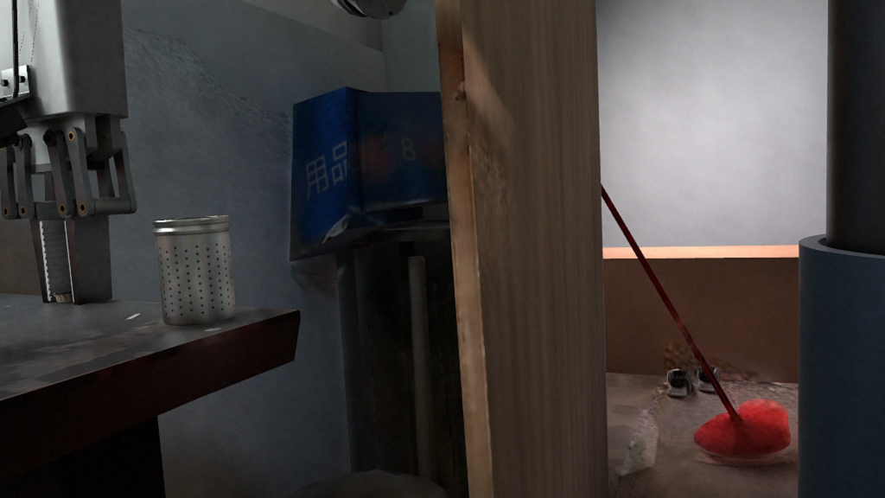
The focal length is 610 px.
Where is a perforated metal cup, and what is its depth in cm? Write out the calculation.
Location: (205, 259)
Edge pixels: (190, 217), (198, 324)
Apparent size = √((198 - 190)² + (324 - 217)²) = 107 px
Physical size ≈ 5.4 cm
Distance from the camera = focal length × physical size / apparent size = 610 × 5.4 / 107 = 30.8 cm
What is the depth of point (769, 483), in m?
1.663
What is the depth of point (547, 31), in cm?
104.1
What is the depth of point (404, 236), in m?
1.307
